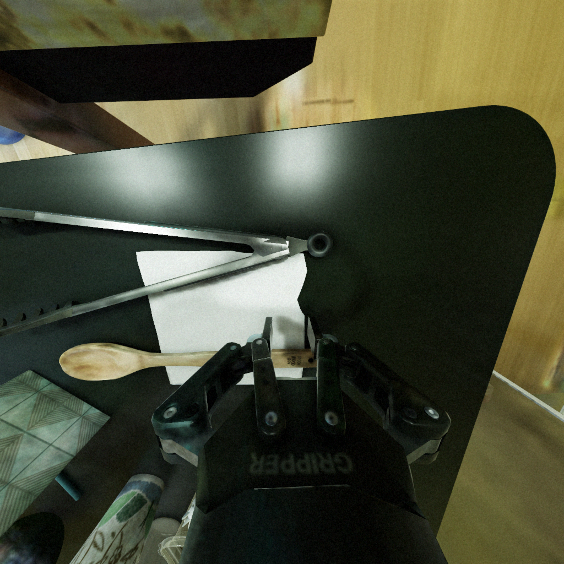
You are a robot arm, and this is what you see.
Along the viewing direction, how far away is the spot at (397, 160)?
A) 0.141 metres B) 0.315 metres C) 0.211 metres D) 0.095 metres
A)
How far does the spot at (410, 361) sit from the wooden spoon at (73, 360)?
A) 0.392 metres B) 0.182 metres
A)
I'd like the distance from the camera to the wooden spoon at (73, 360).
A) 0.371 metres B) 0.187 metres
B)
